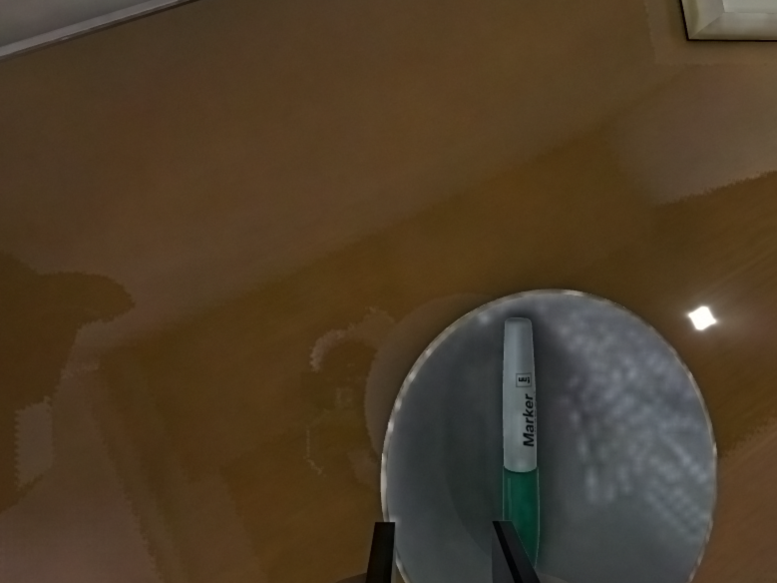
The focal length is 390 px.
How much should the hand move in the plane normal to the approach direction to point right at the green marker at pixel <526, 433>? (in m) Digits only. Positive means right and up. 0.055, 0.015
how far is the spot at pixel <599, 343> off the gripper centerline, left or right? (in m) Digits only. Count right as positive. 0.106
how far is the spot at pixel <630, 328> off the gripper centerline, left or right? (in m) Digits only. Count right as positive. 0.111
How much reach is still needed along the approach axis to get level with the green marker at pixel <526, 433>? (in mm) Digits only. 79
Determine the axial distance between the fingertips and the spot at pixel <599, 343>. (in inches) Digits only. 3.6
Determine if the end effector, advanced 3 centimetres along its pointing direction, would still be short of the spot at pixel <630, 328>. Yes.
